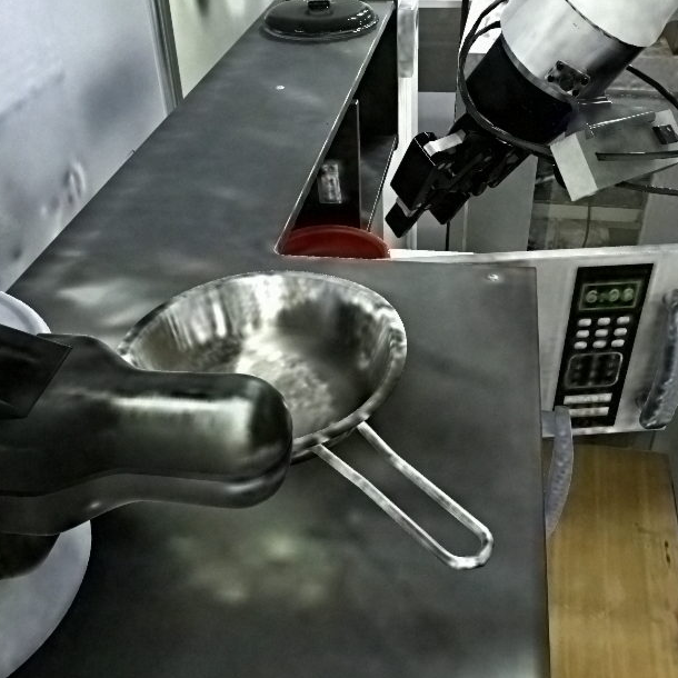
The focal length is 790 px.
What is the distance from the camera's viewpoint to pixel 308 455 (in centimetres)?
31.6

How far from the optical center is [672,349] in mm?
481

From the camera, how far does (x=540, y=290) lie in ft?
1.591

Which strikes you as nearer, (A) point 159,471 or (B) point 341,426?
(A) point 159,471

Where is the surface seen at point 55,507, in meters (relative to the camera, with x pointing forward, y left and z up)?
(0.208, 0.074, -0.044)

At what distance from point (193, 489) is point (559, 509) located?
0.313 m

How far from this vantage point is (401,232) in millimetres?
637

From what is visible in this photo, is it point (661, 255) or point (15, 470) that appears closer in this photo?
point (15, 470)

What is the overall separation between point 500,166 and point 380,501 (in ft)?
1.318

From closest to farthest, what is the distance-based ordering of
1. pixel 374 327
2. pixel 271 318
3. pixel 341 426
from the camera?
pixel 341 426 → pixel 374 327 → pixel 271 318

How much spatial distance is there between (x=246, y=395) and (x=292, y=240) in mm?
514

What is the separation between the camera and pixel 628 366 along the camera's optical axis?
1.721 feet

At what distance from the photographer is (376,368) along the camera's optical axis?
355 mm

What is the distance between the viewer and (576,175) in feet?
1.589

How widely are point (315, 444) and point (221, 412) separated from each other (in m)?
0.100

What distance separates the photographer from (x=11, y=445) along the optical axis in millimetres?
197

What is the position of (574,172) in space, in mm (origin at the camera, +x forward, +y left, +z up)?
(485, -144, 102)
